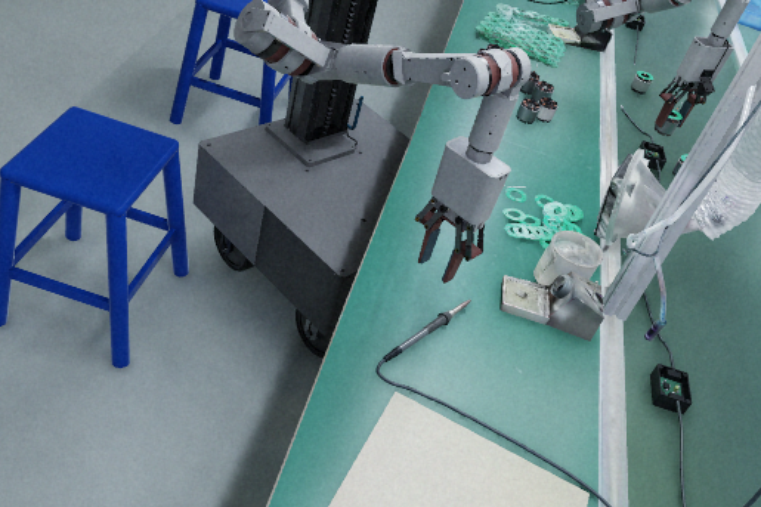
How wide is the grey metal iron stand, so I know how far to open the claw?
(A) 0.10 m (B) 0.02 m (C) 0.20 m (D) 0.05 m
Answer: A
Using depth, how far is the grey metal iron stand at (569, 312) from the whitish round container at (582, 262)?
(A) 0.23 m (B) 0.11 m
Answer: B
